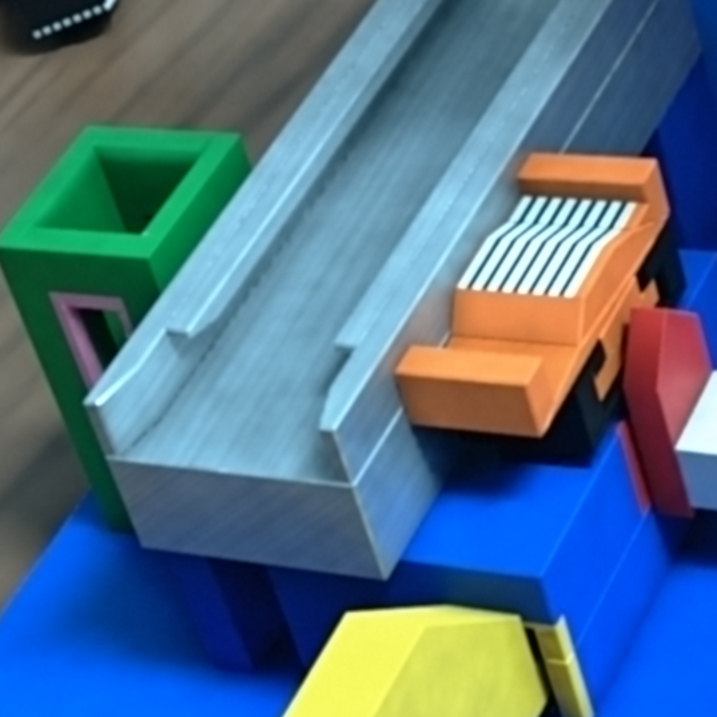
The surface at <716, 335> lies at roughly 15.0 inches from the camera.
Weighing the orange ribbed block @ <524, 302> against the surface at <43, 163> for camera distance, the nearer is the orange ribbed block @ <524, 302>.
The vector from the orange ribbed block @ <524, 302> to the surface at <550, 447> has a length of 0.7 inches.
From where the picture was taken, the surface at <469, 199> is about 14.2 inches away.
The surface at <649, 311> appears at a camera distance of 13.9 inches.
